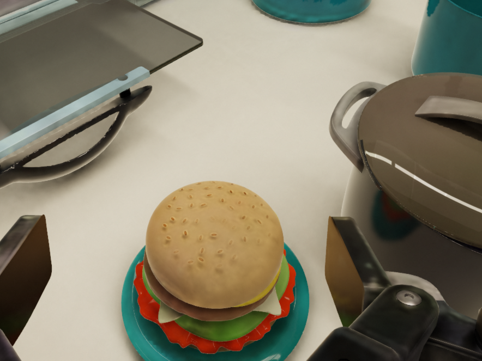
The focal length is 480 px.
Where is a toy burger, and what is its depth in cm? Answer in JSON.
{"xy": [216, 237], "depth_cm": 21.0}
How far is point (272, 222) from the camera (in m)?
0.223
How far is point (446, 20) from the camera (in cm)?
33.4
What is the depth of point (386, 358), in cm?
8.0
